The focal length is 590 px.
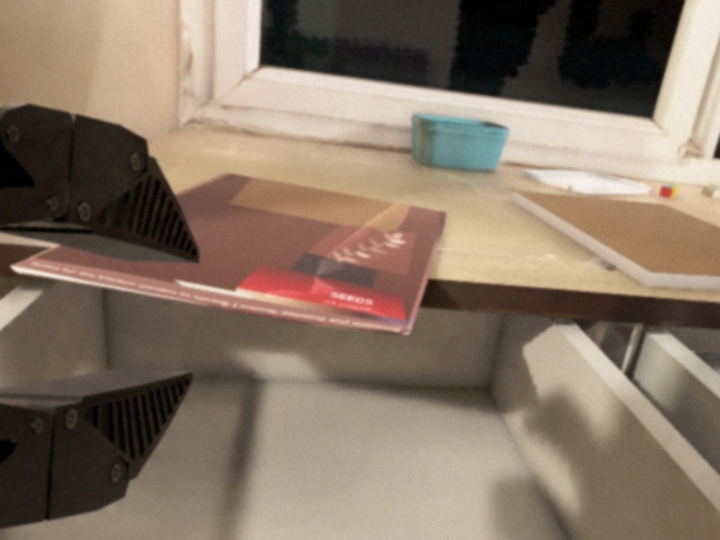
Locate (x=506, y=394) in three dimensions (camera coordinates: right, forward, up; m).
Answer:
(0.131, 0.508, -0.112)

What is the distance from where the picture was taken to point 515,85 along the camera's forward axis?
939 mm

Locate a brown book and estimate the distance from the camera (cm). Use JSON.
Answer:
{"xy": [706, 257], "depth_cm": 48.4}

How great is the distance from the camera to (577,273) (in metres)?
0.444

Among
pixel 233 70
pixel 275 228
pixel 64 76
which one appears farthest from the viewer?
pixel 233 70

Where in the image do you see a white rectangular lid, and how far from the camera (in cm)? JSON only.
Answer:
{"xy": [585, 178], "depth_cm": 91.2}

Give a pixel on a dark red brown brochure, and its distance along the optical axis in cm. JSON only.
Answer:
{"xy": [315, 235], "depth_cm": 44.5}

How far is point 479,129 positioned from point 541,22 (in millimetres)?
236

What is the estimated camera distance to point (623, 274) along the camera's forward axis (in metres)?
0.454

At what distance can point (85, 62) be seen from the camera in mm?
541

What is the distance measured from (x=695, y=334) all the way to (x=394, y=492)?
491mm

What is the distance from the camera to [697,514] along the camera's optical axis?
253mm

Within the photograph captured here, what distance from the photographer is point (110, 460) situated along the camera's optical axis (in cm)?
15.3

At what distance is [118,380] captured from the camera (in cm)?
17.5

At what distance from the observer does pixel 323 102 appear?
35.80 inches

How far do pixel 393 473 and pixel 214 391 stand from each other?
17.6 cm

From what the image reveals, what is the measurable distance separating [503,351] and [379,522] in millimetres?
209

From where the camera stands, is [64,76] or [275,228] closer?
[275,228]

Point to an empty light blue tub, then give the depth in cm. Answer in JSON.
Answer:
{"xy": [469, 152], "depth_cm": 83.4}

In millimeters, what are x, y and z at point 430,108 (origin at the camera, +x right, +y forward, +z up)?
(113, 920, 248)
